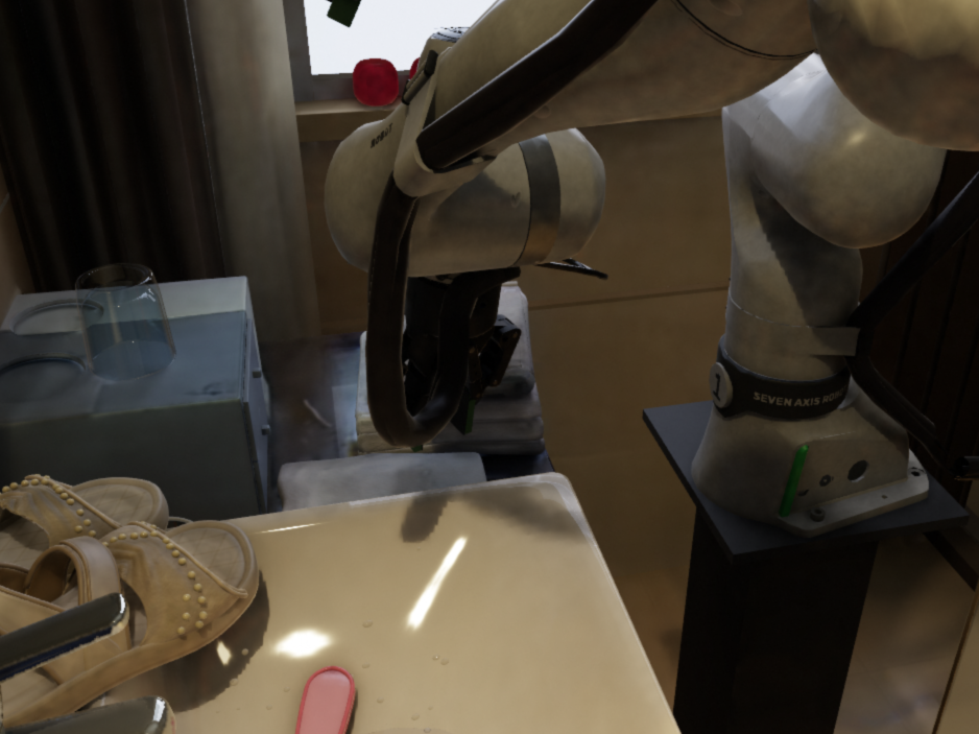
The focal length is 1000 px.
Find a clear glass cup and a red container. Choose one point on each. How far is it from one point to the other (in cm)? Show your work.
Clear glass cup: pixel (130, 348), depth ≈ 85.7 cm
Red container: pixel (380, 92), depth ≈ 131.3 cm
Difference across the image ≈ 37.2 cm
Depth difference = 131.3 - 85.7 = 45.6 cm
Total distance = √(difference across the image² + depth difference²) = √(37.2² + 45.6²) = 58.8 cm
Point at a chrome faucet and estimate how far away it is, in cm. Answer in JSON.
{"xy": [139, 729], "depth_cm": 47.8}
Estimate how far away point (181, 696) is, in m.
0.653
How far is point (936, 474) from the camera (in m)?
1.768
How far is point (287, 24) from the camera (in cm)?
129.9
